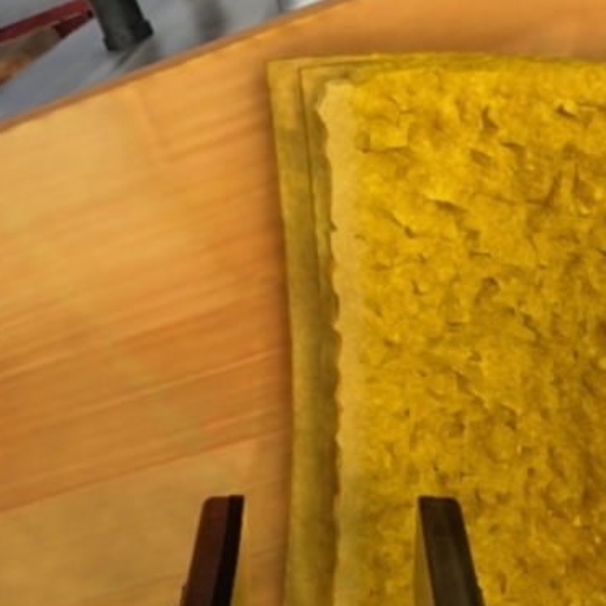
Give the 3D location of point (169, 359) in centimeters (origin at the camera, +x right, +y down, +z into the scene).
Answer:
(-2.7, 1.1, 18.7)

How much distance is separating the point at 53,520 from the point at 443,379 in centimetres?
9.5

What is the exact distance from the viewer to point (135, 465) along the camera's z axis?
0.20m

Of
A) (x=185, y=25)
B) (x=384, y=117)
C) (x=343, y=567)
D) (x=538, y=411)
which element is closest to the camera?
(x=384, y=117)

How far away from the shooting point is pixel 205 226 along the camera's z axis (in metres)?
0.17

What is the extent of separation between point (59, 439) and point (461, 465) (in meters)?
0.08

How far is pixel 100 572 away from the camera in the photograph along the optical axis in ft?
0.70

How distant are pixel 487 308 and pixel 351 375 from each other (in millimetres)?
27

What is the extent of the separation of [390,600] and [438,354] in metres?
0.06

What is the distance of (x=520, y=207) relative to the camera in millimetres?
150

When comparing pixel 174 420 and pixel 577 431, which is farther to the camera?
pixel 174 420

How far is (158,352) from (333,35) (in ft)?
0.23

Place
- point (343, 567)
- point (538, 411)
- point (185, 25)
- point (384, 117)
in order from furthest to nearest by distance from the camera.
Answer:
1. point (185, 25)
2. point (343, 567)
3. point (538, 411)
4. point (384, 117)

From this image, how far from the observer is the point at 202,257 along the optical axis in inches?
6.94

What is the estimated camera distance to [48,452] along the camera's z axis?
198 mm

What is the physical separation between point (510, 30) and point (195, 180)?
6.2 cm

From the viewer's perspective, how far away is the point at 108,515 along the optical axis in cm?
20.5

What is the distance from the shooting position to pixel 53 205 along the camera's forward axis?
172mm

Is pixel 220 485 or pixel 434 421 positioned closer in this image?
pixel 434 421

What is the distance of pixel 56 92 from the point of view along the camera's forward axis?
0.919ft

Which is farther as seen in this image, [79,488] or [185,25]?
[185,25]

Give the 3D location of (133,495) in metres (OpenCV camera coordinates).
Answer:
(-0.037, 0.042, 0.203)

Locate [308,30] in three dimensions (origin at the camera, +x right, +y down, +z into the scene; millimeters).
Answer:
(1, -46, 157)
